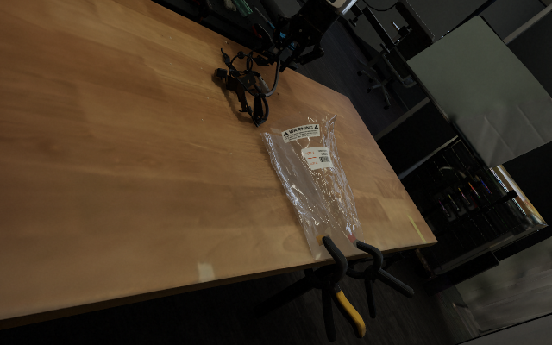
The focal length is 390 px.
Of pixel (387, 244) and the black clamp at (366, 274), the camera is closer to the black clamp at (366, 274).
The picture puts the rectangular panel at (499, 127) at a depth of 170.0 cm.
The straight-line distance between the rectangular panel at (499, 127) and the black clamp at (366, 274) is 126.3 cm.
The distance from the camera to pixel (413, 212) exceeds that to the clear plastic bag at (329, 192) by 48.4 cm.
